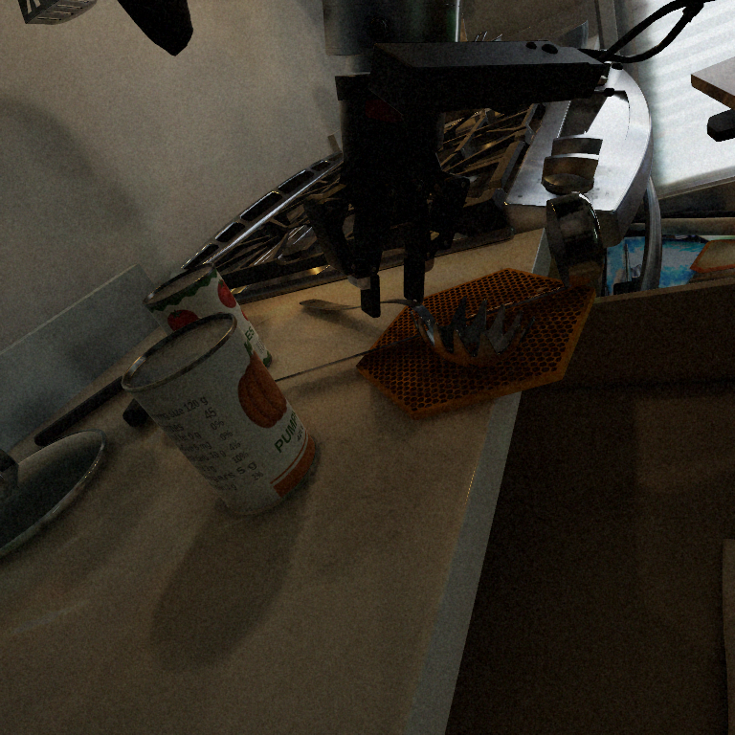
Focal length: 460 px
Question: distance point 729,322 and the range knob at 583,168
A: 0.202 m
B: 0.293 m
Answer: A

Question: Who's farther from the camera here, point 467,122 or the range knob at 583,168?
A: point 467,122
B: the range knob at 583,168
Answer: A

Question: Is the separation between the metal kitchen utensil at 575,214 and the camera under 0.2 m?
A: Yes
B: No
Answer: B

